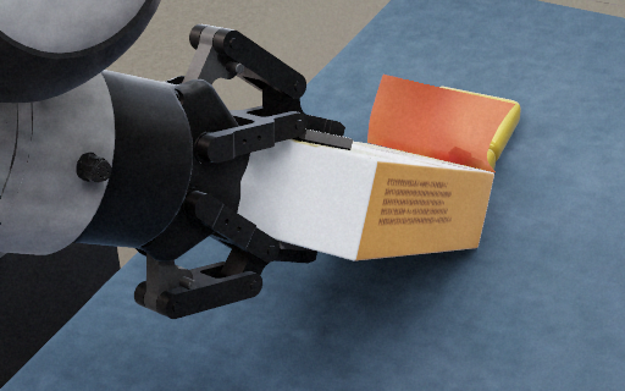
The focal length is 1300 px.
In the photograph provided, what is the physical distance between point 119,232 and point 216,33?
10.5 centimetres

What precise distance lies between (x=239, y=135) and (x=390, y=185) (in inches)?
3.43

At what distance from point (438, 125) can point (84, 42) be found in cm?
48.2

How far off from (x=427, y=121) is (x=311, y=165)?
23.5cm

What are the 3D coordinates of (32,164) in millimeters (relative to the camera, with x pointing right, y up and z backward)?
(-105, 12, -484)

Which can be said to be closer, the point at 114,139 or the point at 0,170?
the point at 0,170

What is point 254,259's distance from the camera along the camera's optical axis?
2.063 ft

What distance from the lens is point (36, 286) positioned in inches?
34.65

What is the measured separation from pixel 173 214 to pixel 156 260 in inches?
1.81

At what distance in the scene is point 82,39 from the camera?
0.380 metres

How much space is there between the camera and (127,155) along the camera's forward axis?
52.4cm

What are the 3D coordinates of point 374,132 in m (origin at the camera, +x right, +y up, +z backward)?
(0.041, 0.041, -0.854)

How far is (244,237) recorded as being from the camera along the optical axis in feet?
1.992

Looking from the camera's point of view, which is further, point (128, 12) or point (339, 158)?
point (339, 158)

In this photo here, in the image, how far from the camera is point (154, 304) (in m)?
0.594

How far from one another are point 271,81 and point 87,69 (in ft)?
0.708

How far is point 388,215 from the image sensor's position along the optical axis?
0.646 meters

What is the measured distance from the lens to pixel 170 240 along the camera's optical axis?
1.913ft

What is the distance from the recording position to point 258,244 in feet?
2.039

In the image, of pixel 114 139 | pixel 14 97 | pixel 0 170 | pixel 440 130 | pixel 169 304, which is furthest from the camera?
pixel 440 130

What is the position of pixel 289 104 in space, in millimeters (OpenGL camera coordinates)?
(-11, 44, -624)

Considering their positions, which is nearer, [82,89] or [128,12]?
[128,12]

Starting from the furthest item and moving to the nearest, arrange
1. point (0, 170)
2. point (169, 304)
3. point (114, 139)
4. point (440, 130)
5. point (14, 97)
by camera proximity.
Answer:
point (440, 130)
point (169, 304)
point (114, 139)
point (0, 170)
point (14, 97)
